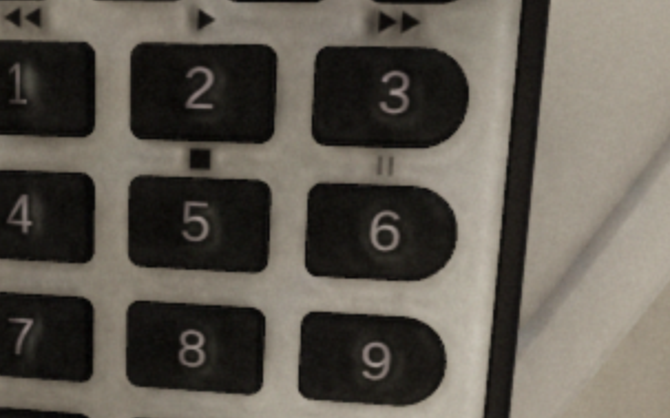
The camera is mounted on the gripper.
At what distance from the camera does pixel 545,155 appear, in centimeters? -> 11.4 centimeters, roughly.
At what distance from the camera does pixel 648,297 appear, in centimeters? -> 11.0 centimeters, roughly.
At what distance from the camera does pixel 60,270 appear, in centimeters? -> 4.6 centimeters, roughly.
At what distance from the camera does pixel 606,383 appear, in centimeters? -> 23.1 centimeters, roughly.
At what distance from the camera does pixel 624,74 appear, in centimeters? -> 11.4 centimeters, roughly.
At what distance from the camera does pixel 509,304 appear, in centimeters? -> 4.7 centimeters, roughly.
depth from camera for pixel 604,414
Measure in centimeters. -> Looks like 23.1 centimeters.
